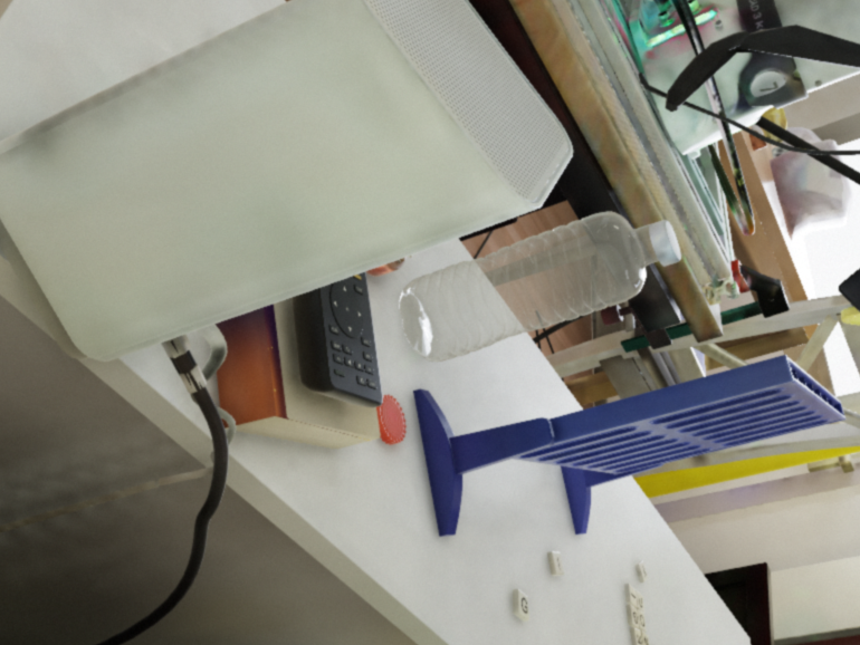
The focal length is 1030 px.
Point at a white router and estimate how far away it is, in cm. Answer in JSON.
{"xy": [267, 123], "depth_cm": 36.8}
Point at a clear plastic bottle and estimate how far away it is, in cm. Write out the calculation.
Position in the image: (554, 288)
Edges: (403, 328), (651, 243)
Apparent size = sqrt((651 - 403)^2 + (328 - 243)^2) = 262 px
Real size: about 18.1 cm
Distance = focal length * real size / apparent size = 1030 * 18.1 / 262 = 71.2 cm
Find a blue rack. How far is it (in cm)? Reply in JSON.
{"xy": [753, 397], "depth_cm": 65.1}
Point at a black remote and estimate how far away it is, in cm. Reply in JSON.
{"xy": [331, 357], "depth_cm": 53.0}
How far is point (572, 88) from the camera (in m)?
1.043
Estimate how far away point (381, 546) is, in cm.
62.1
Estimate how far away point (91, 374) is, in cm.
49.4
